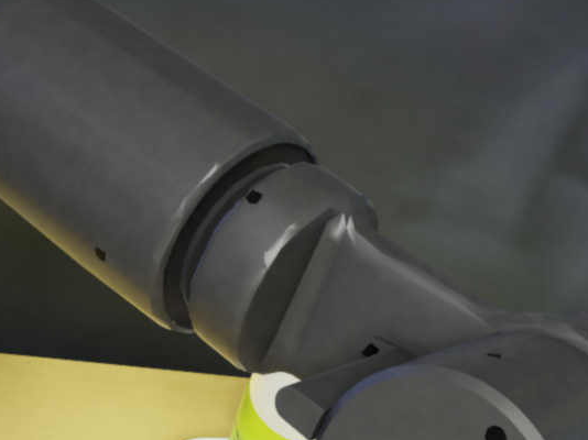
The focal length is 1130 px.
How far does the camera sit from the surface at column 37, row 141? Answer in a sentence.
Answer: From the viewpoint of this photo, the surface at column 37, row 141 is 0.31 m away.
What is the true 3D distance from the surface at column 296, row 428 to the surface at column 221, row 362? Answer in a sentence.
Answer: The surface at column 296, row 428 and the surface at column 221, row 362 sit about 1.25 m from each other.
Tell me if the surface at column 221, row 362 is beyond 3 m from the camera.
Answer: No
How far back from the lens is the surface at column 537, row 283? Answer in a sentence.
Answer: In this image, the depth of the surface at column 537, row 283 is roughly 1.22 m.
